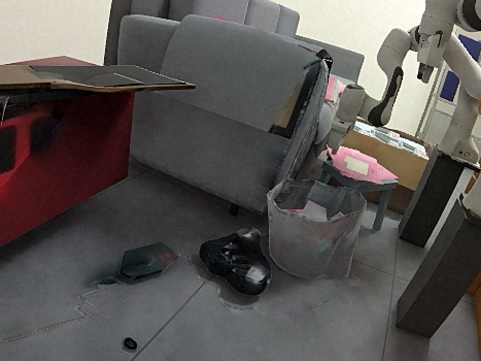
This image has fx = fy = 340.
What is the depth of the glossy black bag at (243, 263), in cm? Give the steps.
Actual size ≈ 17.9 cm
Opposite edges: (213, 274), (265, 256)
Size in the image = √((265 − 213)² + (274 − 256)²) = 55 px
Distance from the camera = focal length × actual size / size in the image = 340 × 17.9 / 55 = 110.7 cm
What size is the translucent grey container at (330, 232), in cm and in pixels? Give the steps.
Actual size ≈ 34.6 cm
Opposite edges: (300, 277), (320, 182)
Size in the image = √((320 − 300)² + (277 − 182)²) = 97 px
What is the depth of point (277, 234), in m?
1.130
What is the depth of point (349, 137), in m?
1.739
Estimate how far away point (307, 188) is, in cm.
123.8
